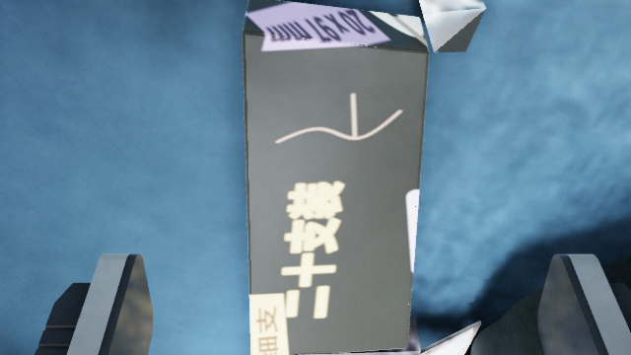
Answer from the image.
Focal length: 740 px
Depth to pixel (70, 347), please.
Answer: 4.7 in
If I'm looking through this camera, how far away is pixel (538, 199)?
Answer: 8.6 in
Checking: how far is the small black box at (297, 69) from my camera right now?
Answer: 6.7 in
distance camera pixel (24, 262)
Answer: 9.2 in
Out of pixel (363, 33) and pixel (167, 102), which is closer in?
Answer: pixel (363, 33)
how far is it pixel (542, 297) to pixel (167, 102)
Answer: 4.3 in
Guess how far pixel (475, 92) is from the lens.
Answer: 7.7 in
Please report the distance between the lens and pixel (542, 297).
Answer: 5.7 in
